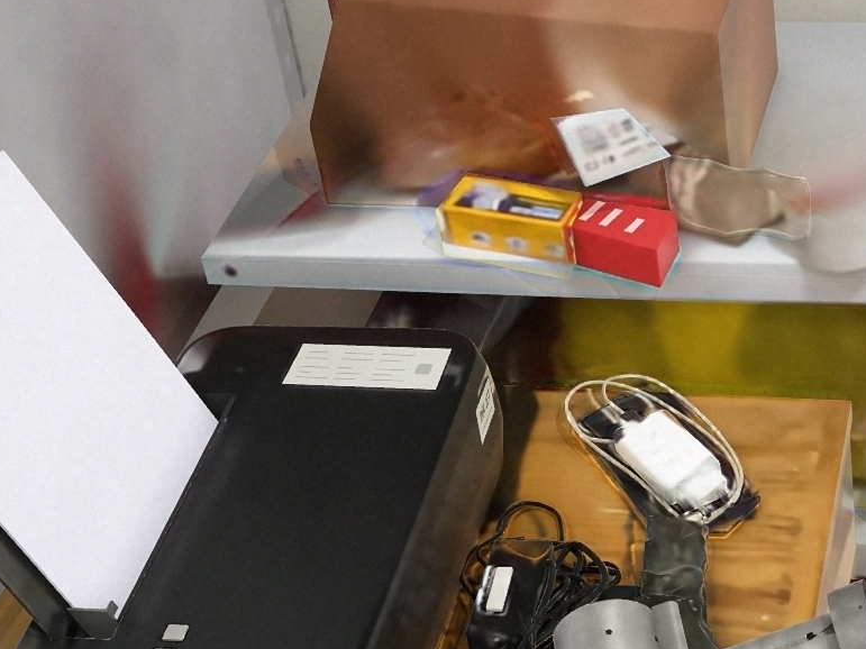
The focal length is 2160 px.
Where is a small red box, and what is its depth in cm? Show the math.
Pixel: (643, 232)
Edge pixels: (574, 235), (678, 251)
Size in the image = sqrt((678 - 574)^2 + (251 - 235)^2) = 105 px
True size ≈ 8.0 cm
Distance = focal length * true size / size in the image = 2160 * 8.0 / 105 = 164.6 cm
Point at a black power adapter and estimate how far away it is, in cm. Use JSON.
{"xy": [526, 592], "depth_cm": 143.5}
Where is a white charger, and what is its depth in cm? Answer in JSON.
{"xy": [684, 472], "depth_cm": 153.3}
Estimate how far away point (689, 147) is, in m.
1.658
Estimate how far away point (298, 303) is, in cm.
207.5
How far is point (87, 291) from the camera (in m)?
1.439
